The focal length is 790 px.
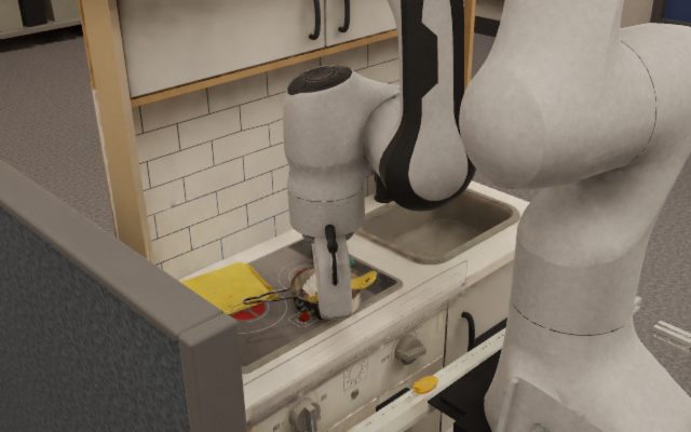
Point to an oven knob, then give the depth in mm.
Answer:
[311, 412], 915 mm

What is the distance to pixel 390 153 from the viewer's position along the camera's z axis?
782 mm

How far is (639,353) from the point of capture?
714 millimetres

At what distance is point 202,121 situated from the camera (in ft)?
3.390

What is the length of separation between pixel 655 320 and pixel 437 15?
5.301 ft

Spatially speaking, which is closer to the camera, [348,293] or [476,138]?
[476,138]

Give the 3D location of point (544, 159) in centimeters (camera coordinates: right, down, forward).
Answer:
(14.2, -4.0, 56.1)

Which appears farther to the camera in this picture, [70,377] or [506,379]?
[70,377]

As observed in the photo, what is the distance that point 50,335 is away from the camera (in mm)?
821

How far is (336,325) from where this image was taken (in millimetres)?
991

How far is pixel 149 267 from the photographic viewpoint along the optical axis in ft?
2.186

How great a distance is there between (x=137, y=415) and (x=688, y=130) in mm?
529

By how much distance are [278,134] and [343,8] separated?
20.3 centimetres

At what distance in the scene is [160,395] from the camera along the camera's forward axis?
0.650 m

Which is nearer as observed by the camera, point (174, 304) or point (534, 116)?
point (534, 116)

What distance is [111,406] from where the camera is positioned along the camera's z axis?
75.0 cm

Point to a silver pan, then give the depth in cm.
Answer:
(298, 279), 103.7 cm

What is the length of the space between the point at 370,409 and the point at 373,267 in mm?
196

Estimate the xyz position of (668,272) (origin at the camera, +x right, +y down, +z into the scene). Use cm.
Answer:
(95.0, 16.7, 230.8)
